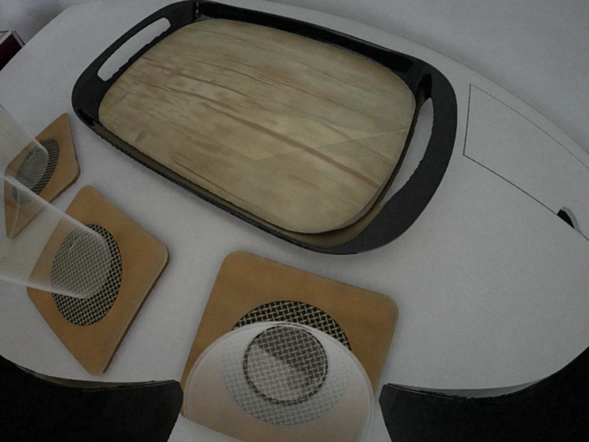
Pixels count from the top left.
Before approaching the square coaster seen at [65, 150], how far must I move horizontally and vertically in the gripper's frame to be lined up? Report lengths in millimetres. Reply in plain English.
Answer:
Move the gripper 287mm to the left and 111mm up.
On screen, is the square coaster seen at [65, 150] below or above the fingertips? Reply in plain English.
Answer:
In the image, the square coaster seen at [65, 150] is above the fingertips.
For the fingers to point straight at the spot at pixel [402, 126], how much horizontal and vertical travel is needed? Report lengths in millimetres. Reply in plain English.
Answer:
Just 122mm to the right and 121mm up.
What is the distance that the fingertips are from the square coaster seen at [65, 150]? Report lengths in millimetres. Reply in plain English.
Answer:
roughly 366mm
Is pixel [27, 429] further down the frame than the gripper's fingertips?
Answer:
Yes.
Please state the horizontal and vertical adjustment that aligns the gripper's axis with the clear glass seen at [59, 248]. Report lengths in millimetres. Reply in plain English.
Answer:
You'd move 159mm to the left and 35mm up.
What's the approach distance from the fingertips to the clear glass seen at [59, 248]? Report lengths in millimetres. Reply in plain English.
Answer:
Approximately 57mm.
